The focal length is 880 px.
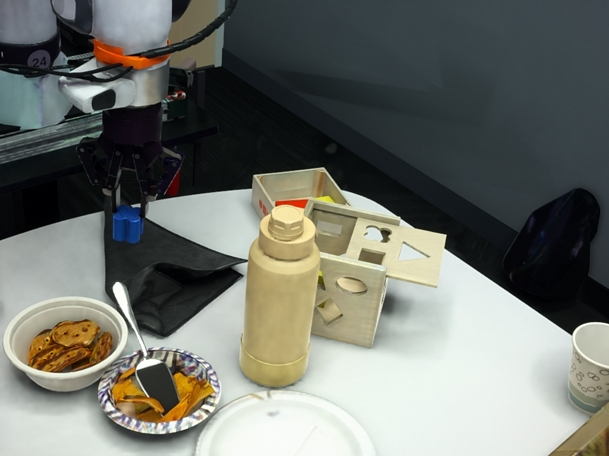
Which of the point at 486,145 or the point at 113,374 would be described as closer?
the point at 113,374

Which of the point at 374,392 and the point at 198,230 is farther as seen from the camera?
the point at 198,230

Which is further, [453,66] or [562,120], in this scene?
[453,66]

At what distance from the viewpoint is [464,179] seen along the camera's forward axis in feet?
9.307

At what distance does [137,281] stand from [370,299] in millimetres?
324

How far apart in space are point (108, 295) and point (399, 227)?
0.435 meters

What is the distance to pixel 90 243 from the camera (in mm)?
1390

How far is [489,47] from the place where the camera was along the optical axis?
8.509ft

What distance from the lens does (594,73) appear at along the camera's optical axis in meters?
2.346

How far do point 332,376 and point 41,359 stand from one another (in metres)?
0.385

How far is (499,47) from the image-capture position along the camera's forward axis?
2.565 m

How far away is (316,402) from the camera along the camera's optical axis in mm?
1132

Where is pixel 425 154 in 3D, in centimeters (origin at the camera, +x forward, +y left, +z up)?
(294.3, -40.7, 24.7)

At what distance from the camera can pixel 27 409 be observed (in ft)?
3.587

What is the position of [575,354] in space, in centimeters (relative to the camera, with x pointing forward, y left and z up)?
(114.6, -35.5, -16.5)

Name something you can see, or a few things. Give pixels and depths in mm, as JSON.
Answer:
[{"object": "blue clover block", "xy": [128, 219], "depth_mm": 1162}, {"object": "wooden toy box", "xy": [364, 302], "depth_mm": 1206}, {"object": "tan water bottle", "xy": [267, 364], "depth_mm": 1139}, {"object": "chip", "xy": [154, 405], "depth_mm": 1056}, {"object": "white bowl", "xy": [104, 314], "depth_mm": 1178}, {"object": "metal serving utensil", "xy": [154, 382], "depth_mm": 1120}]

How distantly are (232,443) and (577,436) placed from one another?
0.420m

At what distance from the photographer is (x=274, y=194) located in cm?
152.6
